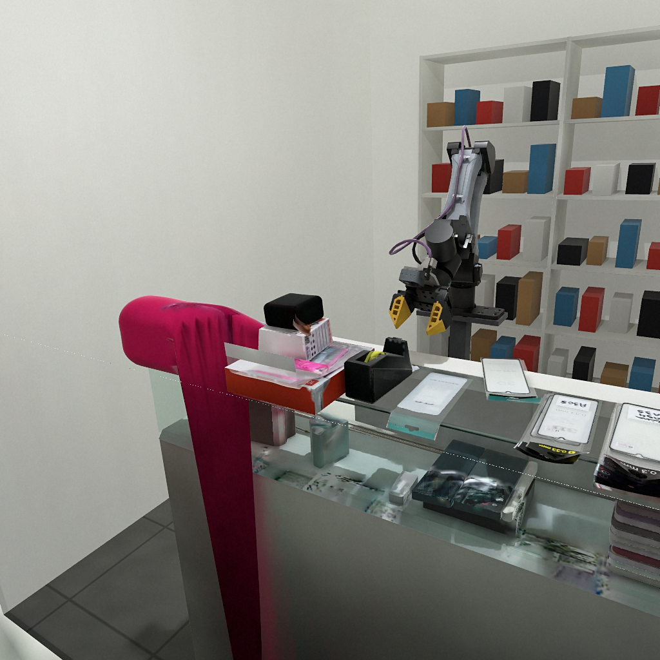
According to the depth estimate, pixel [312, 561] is 113.8 cm from the camera.
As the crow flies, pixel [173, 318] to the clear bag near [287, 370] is 30.7 cm.
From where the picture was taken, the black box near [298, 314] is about 97.2 cm away.
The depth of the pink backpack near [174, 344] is 101.9 cm.
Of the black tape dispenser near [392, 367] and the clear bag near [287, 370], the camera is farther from the black tape dispenser.
